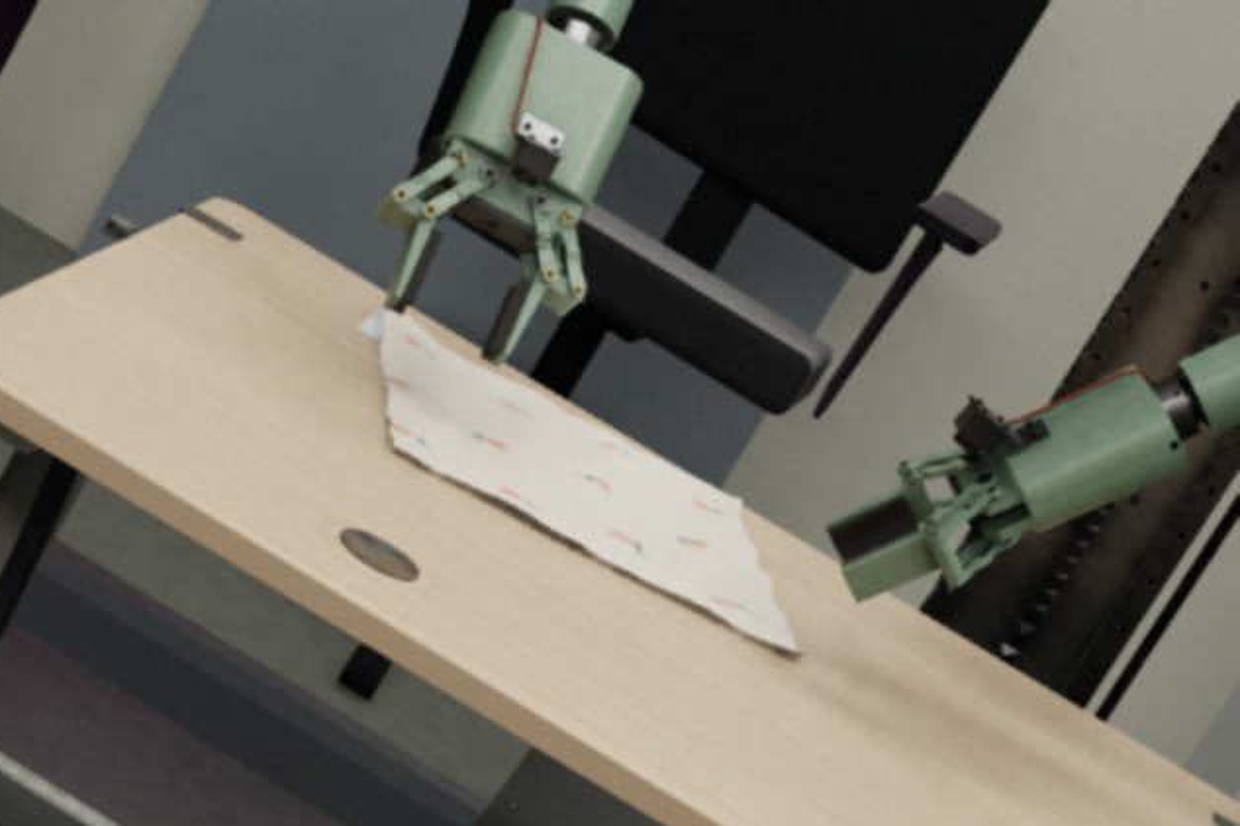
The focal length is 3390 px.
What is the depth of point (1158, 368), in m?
2.47
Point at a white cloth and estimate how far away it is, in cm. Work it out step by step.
Pixel: (686, 519)
Opposite edges: (382, 371), (771, 586)
Size in pixels = √((771 − 382)² + (586 − 371)²) = 444 px
Physical size ≈ 27.4 cm
Depth = focal length × physical size ÷ size in pixels = 3390 × 27.4 ÷ 444 = 209.2 cm
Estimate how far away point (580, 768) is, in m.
1.68
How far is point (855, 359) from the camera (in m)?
3.72
